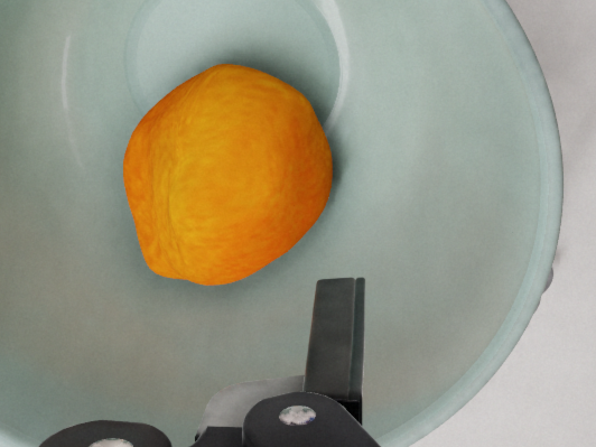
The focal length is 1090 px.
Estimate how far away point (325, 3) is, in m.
0.299
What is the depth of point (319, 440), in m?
0.113
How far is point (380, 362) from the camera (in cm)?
27.9
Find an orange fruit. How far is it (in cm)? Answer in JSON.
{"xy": [197, 211], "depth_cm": 27.2}
